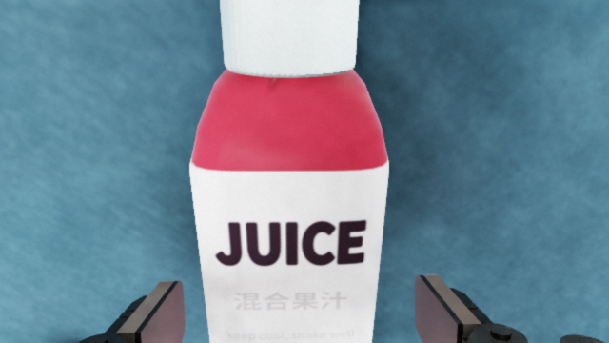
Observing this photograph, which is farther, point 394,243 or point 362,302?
point 394,243

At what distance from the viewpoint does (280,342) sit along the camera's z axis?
12.2cm

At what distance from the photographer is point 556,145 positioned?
16.0cm

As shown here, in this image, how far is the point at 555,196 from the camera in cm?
16.9

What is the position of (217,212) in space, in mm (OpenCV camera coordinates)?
(-23, 11, 104)

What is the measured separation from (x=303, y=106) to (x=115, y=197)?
10.8 cm

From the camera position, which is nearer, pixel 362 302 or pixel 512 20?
pixel 362 302

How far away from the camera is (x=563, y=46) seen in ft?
0.474

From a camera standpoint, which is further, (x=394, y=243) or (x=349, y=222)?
(x=394, y=243)

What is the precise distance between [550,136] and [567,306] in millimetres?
95

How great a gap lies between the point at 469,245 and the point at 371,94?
8.6 centimetres

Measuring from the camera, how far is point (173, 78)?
145mm

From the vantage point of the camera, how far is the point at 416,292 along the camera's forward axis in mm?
141

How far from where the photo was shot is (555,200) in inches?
6.70

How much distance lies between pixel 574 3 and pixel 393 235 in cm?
11.2

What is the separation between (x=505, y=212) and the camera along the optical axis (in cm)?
17.2

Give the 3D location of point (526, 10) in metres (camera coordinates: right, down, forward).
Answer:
(0.080, -0.058, 0.139)
